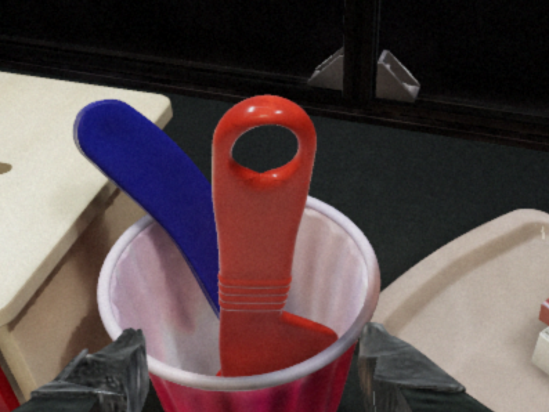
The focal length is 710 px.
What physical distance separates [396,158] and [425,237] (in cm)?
8.0

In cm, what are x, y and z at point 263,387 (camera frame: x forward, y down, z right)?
(21.3, 5.5, -0.3)

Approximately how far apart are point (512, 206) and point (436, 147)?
75mm

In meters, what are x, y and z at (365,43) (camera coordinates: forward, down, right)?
(0.478, -0.109, 0.061)

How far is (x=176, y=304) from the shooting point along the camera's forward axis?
0.303m

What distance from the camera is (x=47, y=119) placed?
0.339 m

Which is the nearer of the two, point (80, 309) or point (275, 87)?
point (80, 309)

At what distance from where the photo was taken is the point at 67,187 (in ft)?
0.978

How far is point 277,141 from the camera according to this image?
50.6 centimetres

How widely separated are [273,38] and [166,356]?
29.6cm

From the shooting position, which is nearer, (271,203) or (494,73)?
(271,203)

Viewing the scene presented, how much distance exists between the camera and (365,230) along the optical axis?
43.1 centimetres

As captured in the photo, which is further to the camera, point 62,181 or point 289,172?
point 62,181

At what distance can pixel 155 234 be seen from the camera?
0.925 ft

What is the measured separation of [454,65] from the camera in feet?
1.612

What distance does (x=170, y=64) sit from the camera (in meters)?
0.563

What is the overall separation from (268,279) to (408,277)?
0.193 meters
